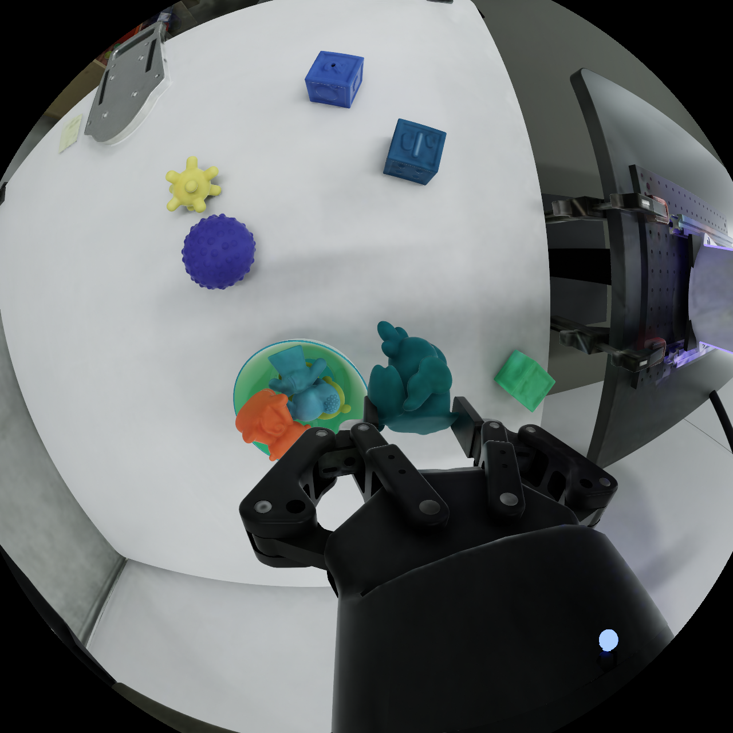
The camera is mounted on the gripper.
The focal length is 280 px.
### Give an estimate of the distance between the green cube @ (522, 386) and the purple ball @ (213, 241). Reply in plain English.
Estimated: 0.39 m.

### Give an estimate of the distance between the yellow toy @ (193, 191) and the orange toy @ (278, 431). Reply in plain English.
Estimated: 0.29 m.

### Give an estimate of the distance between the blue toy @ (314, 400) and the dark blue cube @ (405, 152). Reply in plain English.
Estimated: 0.28 m.

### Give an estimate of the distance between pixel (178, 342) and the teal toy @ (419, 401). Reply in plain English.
Estimated: 0.36 m.

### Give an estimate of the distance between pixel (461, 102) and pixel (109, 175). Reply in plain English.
Estimated: 0.53 m.

